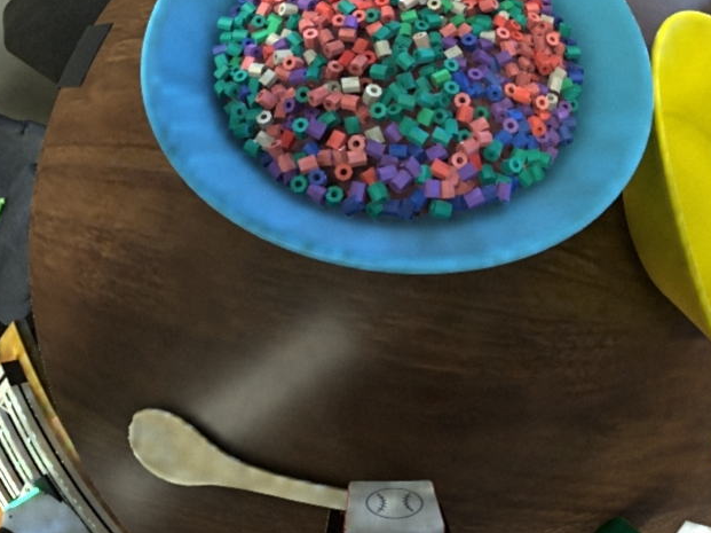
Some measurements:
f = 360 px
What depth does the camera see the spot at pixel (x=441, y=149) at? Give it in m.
0.105 m

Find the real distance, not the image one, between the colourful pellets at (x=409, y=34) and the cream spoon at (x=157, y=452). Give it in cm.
21.3 cm

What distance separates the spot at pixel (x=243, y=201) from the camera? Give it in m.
0.093 m

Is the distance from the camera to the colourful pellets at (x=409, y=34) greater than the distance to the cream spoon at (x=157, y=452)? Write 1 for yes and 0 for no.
0

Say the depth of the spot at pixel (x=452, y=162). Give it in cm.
10.6 cm

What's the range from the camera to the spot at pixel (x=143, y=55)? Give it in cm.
9.1 cm

